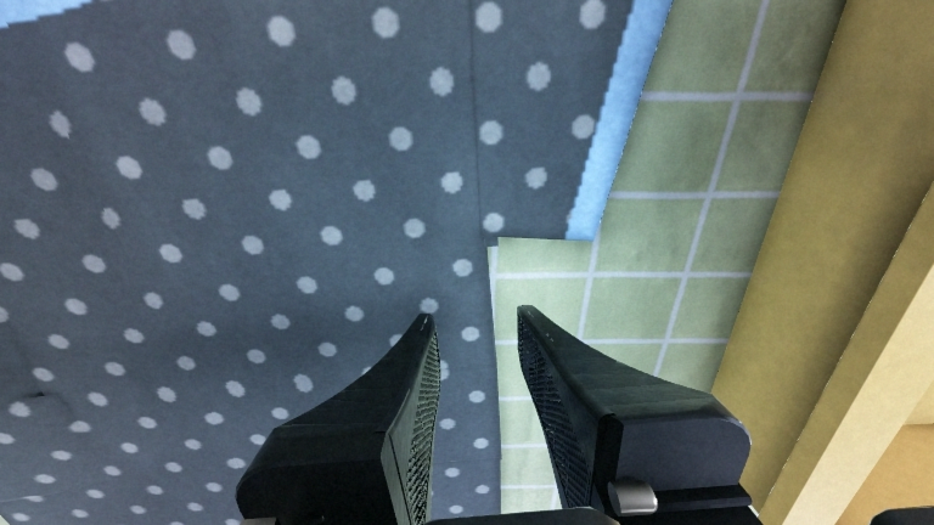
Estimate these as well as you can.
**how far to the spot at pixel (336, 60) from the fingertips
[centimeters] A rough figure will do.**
roughly 11 centimeters

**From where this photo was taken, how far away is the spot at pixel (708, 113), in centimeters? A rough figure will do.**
roughly 12 centimeters

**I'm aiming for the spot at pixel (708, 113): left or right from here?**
right

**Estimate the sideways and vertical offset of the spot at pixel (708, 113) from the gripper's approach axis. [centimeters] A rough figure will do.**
right 9 centimeters, then up 8 centimeters

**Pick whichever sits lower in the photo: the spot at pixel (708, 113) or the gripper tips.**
the gripper tips

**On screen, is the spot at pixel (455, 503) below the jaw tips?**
yes

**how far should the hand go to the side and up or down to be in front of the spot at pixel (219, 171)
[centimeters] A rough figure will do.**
left 10 centimeters, then up 6 centimeters

